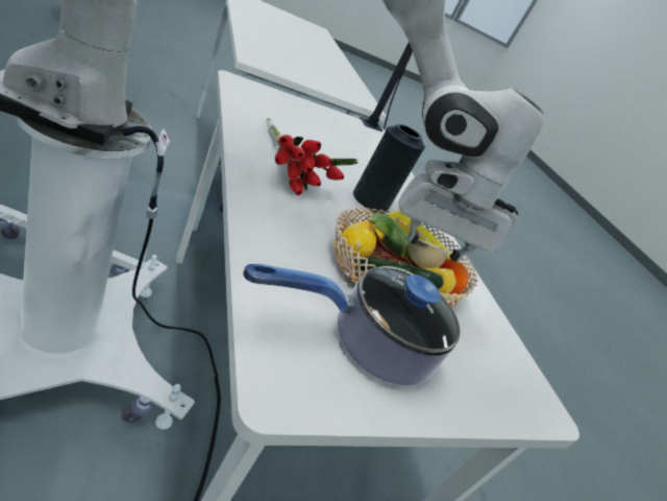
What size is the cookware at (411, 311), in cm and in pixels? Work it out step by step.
Real size ≈ 17.1 cm
Edge pixels: (369, 269), (449, 349)
Size in the image = √((449 − 369)² + (349 − 269)²) = 113 px
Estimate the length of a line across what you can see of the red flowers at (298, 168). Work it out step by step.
Real size ≈ 11.1 cm
Edge pixels: (290, 186), (312, 139)
Size in the image = √((312 − 290)² + (186 − 139)²) = 52 px
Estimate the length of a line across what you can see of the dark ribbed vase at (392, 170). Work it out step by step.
Real size ≈ 9.6 cm
Edge pixels: (371, 158), (407, 178)
Size in the image = √((407 − 371)² + (178 − 158)²) = 41 px
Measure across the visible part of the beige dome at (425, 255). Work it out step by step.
Real size ≈ 7.1 cm
Edge pixels: (408, 248), (443, 262)
Size in the image = √((443 − 408)² + (262 − 248)²) = 38 px
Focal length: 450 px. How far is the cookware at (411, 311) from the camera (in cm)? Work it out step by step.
Depth = focal length × real size / size in the image = 450 × 17.1 / 113 = 68.1 cm
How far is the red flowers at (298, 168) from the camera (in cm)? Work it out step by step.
Depth = focal length × real size / size in the image = 450 × 11.1 / 52 = 96.1 cm
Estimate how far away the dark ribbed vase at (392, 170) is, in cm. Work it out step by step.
Depth = focal length × real size / size in the image = 450 × 9.6 / 41 = 105.4 cm
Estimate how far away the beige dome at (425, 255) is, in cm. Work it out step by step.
Depth = focal length × real size / size in the image = 450 × 7.1 / 38 = 84.1 cm
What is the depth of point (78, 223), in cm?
94.1
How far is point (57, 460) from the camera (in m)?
1.092
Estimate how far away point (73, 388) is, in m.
1.237
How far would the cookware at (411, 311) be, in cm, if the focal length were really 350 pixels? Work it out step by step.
Depth = focal length × real size / size in the image = 350 × 17.1 / 113 = 53.0 cm
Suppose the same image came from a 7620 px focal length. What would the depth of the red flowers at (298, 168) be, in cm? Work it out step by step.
Depth = focal length × real size / size in the image = 7620 × 11.1 / 52 = 1626.6 cm
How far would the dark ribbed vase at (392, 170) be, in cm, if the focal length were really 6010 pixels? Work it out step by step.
Depth = focal length × real size / size in the image = 6010 × 9.6 / 41 = 1407.2 cm
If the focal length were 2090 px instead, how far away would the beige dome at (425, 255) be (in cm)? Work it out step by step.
Depth = focal length × real size / size in the image = 2090 × 7.1 / 38 = 390.5 cm
